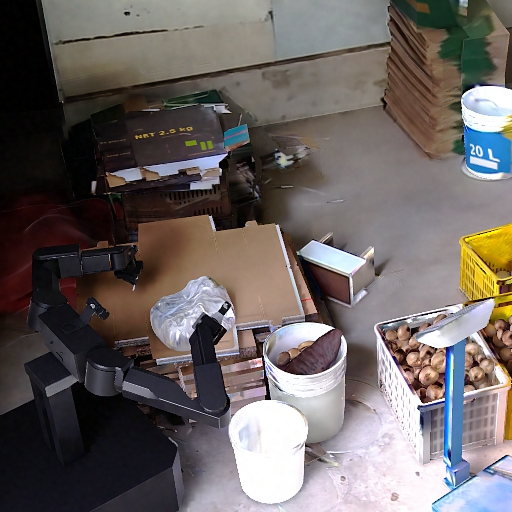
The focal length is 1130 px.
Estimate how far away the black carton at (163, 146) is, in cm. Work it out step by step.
Physical span ≈ 52.1 cm
Opposite edges: (102, 157), (223, 137)
Span in pixels = √((223 - 102)² + (157 - 137)²) = 123 px
Distance = focal length · physical span / span in pixels = 1130 · 52.1 / 123 = 478.6 cm
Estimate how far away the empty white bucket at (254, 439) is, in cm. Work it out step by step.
Physical span ≈ 35.3 cm
Opposite edges: (268, 400), (268, 503)
Span in pixels = 503 - 400 = 103 px
Distance = focal length · physical span / span in pixels = 1130 · 35.3 / 103 = 387.3 cm
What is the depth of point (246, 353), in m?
4.165
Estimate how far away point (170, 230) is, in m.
4.745
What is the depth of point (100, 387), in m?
3.486
